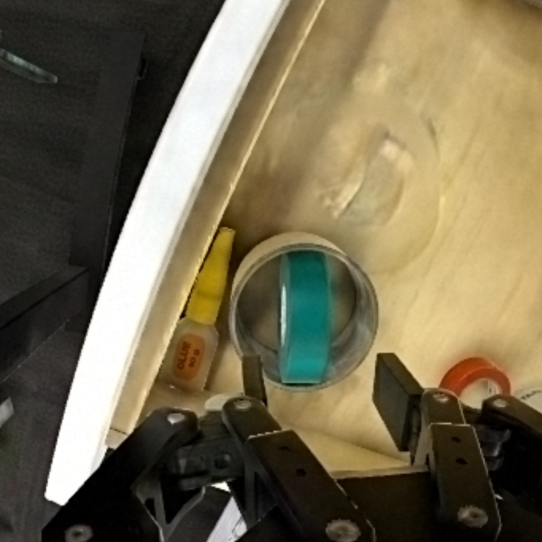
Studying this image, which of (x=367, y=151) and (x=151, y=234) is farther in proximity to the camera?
(x=367, y=151)

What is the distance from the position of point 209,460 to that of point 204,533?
1.286m

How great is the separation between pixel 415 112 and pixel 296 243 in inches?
4.75

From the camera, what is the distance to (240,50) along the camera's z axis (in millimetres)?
151

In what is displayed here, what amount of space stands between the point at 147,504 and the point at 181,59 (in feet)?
3.223

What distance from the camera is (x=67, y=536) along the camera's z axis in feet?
0.217

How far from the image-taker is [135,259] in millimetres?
164

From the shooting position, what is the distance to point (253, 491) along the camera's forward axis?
3.76 inches

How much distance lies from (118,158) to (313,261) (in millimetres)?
755

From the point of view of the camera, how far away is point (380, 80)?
10.01 inches

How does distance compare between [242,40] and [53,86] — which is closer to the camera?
[242,40]

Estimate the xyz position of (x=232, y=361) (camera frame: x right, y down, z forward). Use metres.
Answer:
(-0.025, 0.058, 0.285)

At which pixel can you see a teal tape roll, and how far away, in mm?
(298,283), 211 mm

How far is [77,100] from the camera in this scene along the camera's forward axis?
35.79 inches

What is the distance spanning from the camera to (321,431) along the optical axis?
11.77 inches

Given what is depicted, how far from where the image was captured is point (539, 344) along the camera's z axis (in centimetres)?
29.6

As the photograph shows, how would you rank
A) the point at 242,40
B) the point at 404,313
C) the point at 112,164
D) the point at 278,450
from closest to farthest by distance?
1. the point at 278,450
2. the point at 242,40
3. the point at 404,313
4. the point at 112,164

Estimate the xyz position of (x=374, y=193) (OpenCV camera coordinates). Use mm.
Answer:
(63, -48, 268)
